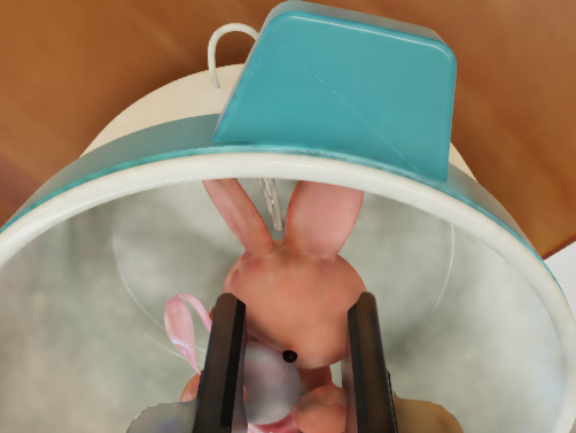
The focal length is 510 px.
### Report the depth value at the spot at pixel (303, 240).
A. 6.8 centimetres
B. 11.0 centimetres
B

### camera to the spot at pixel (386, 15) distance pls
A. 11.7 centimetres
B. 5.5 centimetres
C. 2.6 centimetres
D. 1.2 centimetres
A

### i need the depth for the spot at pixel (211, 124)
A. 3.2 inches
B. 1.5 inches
A

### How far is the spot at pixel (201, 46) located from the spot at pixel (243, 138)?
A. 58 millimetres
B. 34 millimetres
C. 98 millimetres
A

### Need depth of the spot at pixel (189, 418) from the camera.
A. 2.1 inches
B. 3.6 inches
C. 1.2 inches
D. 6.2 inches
B

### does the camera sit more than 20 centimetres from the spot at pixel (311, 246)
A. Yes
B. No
B

